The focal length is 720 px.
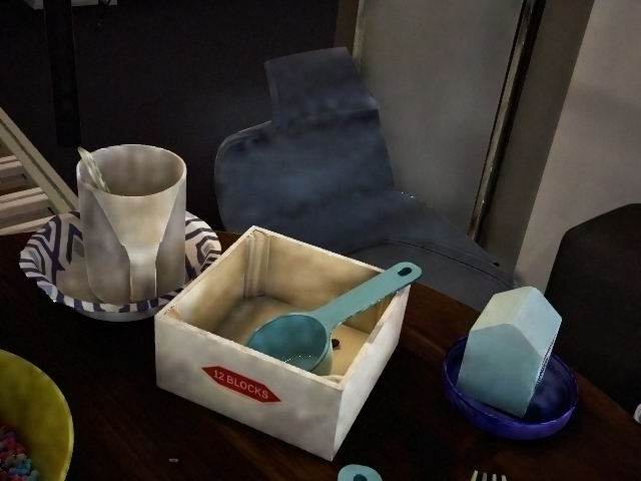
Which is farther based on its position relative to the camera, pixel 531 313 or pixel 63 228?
pixel 63 228

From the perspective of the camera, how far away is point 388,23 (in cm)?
188.8

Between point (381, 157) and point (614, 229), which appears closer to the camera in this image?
point (614, 229)

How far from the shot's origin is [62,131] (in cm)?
128.2

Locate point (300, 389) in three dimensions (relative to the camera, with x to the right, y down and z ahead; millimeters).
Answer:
(-12, 89, 434)

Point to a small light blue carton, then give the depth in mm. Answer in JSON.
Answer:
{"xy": [498, 342], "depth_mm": 482}

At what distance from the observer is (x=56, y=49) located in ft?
3.940

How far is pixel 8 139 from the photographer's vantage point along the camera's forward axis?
1.186 metres

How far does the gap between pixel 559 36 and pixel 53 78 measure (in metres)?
1.174

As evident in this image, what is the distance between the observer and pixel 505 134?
76.44 inches

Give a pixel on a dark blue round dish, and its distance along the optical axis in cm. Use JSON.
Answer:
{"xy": [560, 384], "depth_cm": 53.5}

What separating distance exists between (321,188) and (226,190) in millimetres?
283

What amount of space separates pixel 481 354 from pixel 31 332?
0.321m

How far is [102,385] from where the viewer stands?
1.604 feet

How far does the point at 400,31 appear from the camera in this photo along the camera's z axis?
74.29 inches

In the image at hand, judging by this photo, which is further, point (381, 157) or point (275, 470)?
point (381, 157)

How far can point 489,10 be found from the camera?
1.784 meters

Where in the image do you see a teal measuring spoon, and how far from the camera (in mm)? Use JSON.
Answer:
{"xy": [296, 348], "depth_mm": 514}

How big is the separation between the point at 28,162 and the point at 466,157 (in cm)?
121.8

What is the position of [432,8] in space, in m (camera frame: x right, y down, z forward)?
(0.283, -0.587, 1.830)
